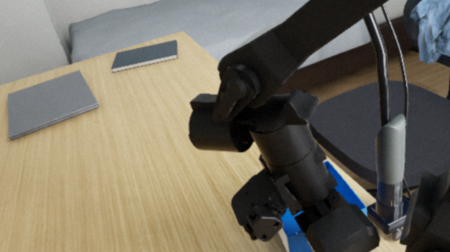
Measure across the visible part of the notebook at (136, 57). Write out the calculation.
Real span ≈ 21.0 cm
Endpoints: (113, 63), (177, 48)
Span in the image = sqrt((177 - 113)^2 + (63 - 48)^2) = 66 px
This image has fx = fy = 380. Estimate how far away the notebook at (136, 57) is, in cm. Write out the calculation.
Depth = focal length * real span / span in the image = 380 * 21.0 / 66 = 120.9 cm
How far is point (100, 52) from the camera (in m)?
2.056
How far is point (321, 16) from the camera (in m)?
0.287
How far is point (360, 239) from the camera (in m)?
0.350
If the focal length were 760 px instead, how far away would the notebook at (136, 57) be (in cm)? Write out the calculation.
Depth = focal length * real span / span in the image = 760 * 21.0 / 66 = 241.8 cm
